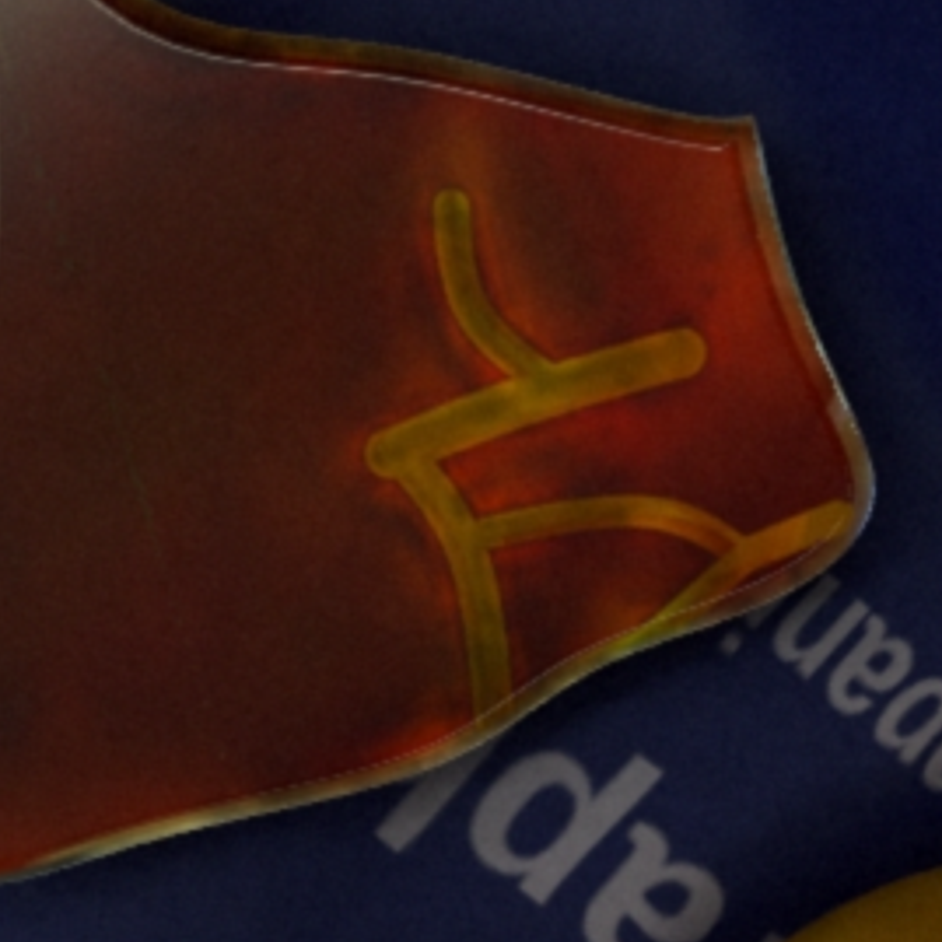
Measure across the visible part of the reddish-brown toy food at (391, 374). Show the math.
True span: about 5.4 cm
Edges: (309, 801), (453, 56)
Span in pixels = sqrt((453 - 309)^2 + (801 - 56)^2) = 759 px
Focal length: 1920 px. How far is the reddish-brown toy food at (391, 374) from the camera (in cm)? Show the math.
Depth = focal length * true span / span in pixels = 1920 * 5.4 / 759 = 13.7 cm
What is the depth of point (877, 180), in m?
0.147
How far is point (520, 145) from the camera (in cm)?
13.3
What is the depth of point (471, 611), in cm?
14.0
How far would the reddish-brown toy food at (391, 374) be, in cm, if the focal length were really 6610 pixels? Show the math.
Depth = focal length * true span / span in pixels = 6610 * 5.4 / 759 = 47.0 cm
